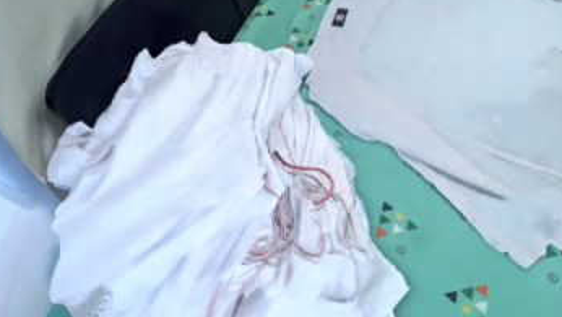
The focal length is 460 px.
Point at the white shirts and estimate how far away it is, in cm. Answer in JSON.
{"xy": [195, 186], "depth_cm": 56.1}
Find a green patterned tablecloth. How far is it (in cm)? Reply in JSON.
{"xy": [471, 293], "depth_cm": 63.7}
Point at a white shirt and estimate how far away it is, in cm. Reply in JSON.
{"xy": [544, 47], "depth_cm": 83.3}
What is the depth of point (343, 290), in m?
0.59
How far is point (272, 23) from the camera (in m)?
0.93
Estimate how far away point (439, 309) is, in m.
0.63
